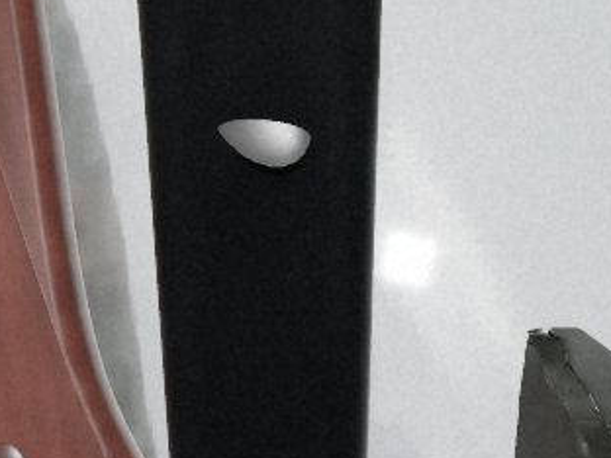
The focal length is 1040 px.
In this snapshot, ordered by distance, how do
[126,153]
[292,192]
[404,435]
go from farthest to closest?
[126,153] → [404,435] → [292,192]

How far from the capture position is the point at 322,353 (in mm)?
117

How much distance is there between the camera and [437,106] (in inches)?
9.81

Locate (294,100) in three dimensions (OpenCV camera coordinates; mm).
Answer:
(-1, -13, 109)

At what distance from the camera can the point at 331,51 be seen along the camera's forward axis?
4.23 inches

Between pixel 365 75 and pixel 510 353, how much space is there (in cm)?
13.8

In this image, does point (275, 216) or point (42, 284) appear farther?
point (42, 284)

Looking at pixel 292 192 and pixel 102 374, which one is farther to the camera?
pixel 102 374

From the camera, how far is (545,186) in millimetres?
242

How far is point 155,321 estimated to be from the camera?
240mm

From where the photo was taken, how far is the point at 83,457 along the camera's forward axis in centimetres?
14.6

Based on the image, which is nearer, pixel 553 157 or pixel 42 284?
pixel 42 284

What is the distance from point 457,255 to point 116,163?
0.083 m

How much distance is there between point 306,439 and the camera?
0.120 m

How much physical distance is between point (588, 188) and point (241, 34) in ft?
0.500

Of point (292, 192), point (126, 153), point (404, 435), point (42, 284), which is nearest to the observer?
point (292, 192)

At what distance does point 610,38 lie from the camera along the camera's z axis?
250 millimetres

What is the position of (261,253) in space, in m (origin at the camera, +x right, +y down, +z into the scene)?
(-0.005, 0.003, 0.114)

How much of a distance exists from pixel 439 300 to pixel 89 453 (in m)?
0.110

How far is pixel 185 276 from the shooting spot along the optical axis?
0.380 ft

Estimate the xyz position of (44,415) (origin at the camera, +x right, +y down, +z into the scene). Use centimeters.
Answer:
(-3.6, 2.6, 14.8)

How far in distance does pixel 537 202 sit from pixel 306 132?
0.142m

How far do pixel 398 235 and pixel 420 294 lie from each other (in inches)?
0.58
